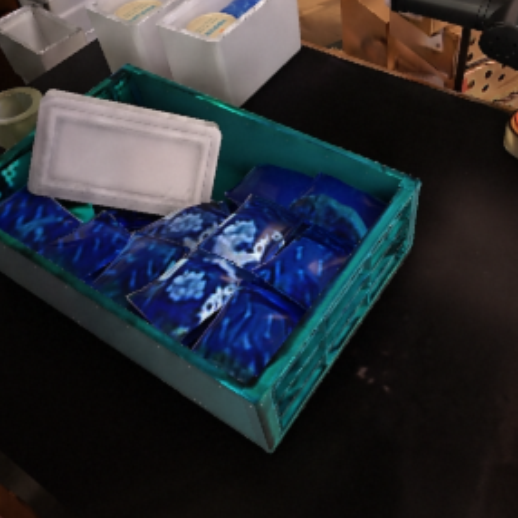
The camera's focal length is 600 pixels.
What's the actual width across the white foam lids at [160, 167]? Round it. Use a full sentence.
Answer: Edge to edge, the white foam lids at [160, 167] span about 16cm.
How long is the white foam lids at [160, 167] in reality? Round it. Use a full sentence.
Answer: Measured end to end, the white foam lids at [160, 167] are approximately 28cm.
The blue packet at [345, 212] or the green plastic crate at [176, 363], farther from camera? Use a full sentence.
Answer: From the camera's viewpoint, the farther of the blue packet at [345, 212] and the green plastic crate at [176, 363] is the blue packet.
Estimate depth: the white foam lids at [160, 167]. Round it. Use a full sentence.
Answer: Judging by eye, the white foam lids at [160, 167] are 99cm from the camera.
